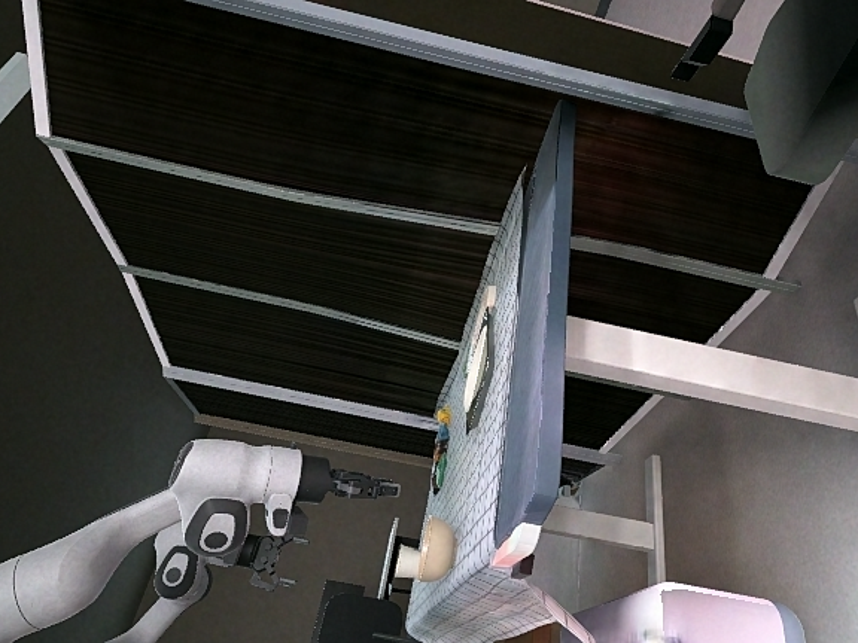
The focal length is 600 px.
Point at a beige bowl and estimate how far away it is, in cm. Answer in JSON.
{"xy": [434, 570], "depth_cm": 102.8}
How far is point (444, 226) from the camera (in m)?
1.419
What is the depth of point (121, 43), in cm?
121.6
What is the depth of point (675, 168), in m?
1.311
